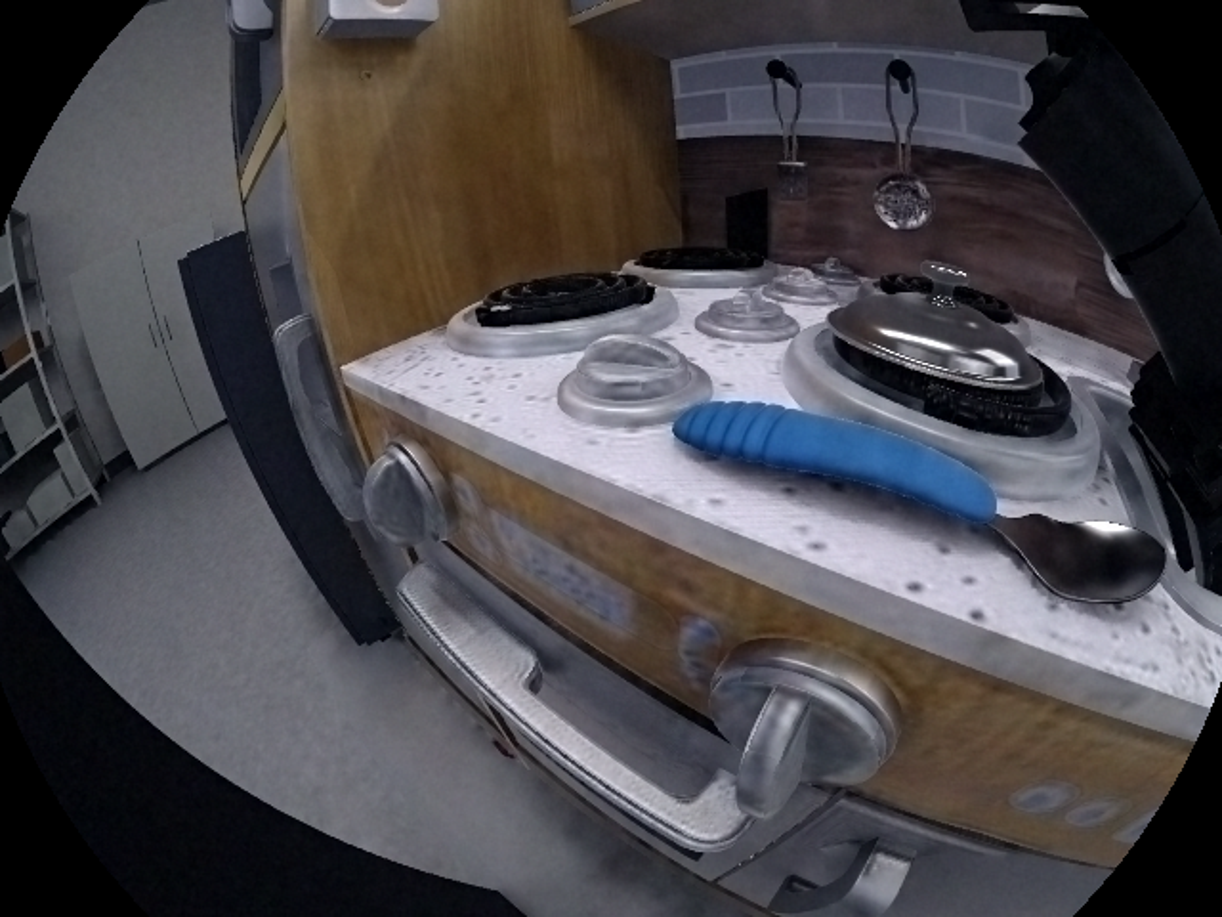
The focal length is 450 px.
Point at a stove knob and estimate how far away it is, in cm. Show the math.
Pixel: (638, 365)
Endpoints: (576, 367), (689, 367)
Size in the image = 689 - 576 = 113 px
Actual size ~ 3.7 cm
Depth = focal length * actual size / size in the image = 450 * 3.7 / 113 = 14.7 cm
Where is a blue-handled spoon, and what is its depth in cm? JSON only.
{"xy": [1075, 568], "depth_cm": 6.0}
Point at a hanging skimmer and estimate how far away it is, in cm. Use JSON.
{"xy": [923, 209], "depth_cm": 24.7}
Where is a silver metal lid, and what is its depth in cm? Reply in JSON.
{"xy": [886, 319], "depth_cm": 12.1}
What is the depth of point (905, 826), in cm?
9.8
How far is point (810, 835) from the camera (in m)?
0.141
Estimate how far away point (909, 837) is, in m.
0.099
